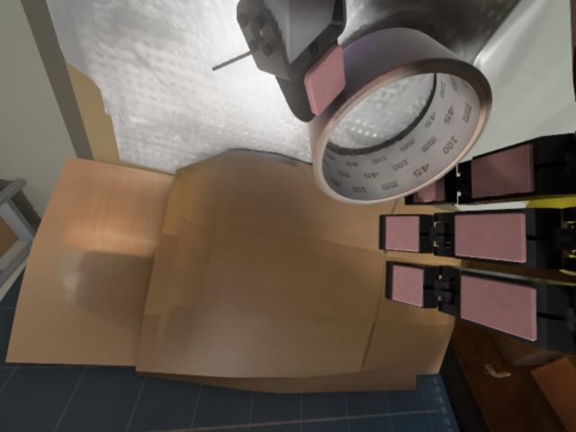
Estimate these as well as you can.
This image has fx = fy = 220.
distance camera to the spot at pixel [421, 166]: 15 cm
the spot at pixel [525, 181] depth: 11 cm
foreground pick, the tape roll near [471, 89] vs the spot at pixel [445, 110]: The tape roll near [471, 89]
